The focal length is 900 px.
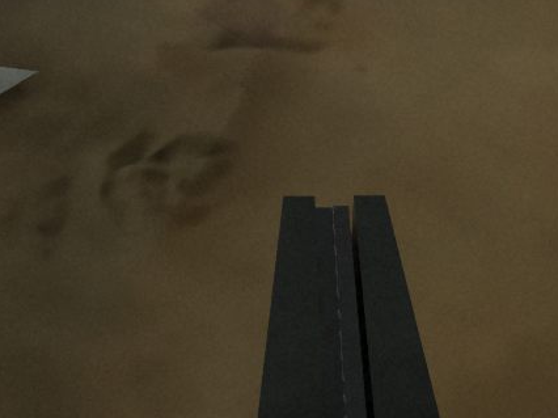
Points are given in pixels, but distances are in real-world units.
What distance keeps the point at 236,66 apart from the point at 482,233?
0.444ft

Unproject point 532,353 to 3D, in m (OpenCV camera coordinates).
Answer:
(0.074, 0.042, 0.263)

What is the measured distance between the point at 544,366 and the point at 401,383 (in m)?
0.18

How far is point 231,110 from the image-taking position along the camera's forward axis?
0.36 m

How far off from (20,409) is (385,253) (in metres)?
0.20

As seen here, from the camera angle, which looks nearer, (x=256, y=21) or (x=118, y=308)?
(x=118, y=308)

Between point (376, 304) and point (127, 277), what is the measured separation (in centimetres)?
21.8

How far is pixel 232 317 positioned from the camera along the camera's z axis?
0.950ft

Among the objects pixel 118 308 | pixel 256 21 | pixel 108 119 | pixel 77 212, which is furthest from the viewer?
pixel 256 21

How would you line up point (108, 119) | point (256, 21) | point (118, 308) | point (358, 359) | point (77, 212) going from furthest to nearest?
point (256, 21), point (108, 119), point (77, 212), point (118, 308), point (358, 359)

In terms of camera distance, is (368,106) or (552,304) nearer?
(552,304)

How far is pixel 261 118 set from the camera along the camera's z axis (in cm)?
35.2

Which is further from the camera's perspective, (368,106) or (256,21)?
(256,21)

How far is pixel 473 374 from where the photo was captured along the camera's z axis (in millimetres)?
262

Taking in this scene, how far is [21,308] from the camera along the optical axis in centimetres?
30.7

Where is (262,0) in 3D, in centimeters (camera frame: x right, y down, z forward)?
(-0.7, -9.4, 40.5)

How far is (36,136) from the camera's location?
366mm

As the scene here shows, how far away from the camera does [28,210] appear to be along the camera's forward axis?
0.34 meters

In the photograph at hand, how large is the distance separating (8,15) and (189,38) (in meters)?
0.10

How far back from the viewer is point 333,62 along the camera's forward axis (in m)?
0.37

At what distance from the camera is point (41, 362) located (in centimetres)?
29.0

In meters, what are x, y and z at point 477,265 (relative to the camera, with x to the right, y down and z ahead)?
(0.064, 0.018, 0.288)

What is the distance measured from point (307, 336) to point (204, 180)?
241 mm
